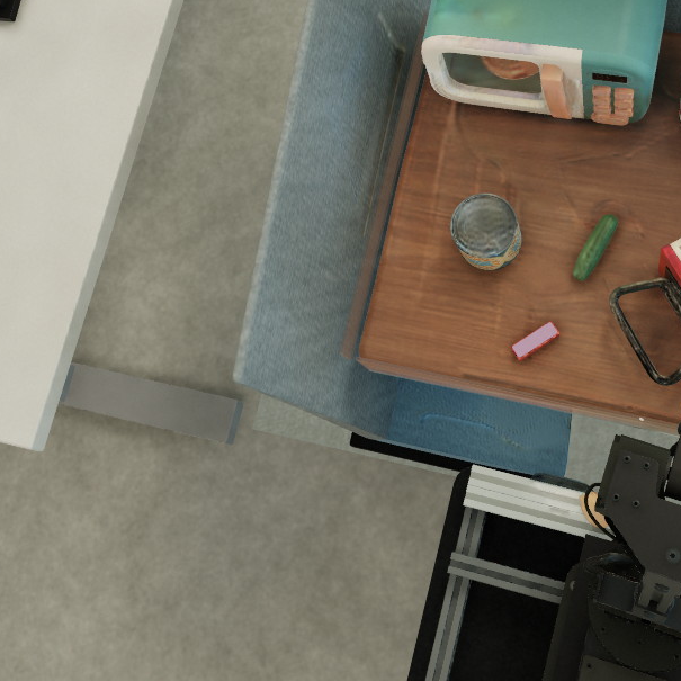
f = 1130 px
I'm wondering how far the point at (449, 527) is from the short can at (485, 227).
294 millimeters

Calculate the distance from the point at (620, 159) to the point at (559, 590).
422 millimeters

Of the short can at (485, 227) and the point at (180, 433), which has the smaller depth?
The short can at (485, 227)

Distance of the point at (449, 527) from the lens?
1134 millimeters

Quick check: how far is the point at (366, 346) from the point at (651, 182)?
331 millimeters

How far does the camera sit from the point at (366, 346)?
1152 millimeters

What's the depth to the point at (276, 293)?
1065 millimeters

